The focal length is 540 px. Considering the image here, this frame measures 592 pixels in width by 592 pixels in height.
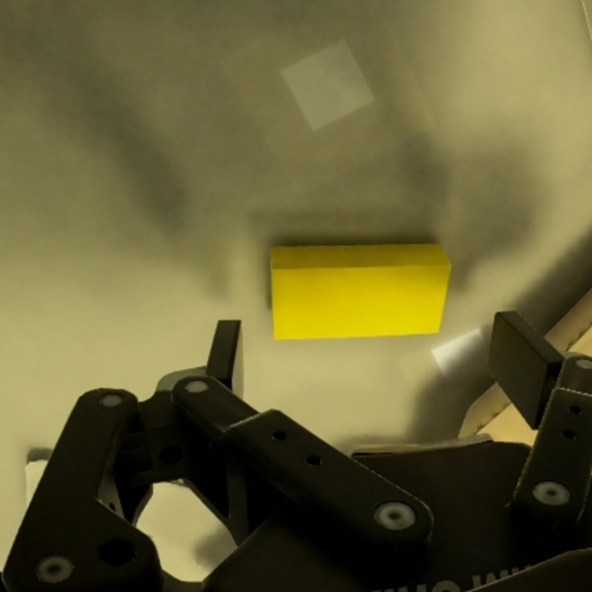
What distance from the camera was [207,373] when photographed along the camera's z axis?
0.416 feet

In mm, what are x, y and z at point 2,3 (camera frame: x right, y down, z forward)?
(-90, -86, 128)

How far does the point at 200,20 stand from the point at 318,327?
106mm

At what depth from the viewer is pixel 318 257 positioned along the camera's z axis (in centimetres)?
17.4

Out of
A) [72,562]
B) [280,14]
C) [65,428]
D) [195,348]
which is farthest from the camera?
[195,348]

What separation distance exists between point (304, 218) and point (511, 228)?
0.076 m

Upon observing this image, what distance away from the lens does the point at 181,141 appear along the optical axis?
0.158m

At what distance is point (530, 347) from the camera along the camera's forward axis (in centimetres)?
13.8

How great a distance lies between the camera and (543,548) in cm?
7.2

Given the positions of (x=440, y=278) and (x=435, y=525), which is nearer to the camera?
(x=435, y=525)

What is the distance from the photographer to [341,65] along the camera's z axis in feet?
0.483

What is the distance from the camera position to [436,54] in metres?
0.146

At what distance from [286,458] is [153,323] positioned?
122mm

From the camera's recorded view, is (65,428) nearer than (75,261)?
Yes

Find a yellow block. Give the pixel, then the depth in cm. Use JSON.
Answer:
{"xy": [315, 284], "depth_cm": 17.2}

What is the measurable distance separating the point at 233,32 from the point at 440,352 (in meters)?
0.145

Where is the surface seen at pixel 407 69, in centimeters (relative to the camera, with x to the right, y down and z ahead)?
(3.4, -6.8, 14.9)

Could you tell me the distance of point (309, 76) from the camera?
14.9 cm
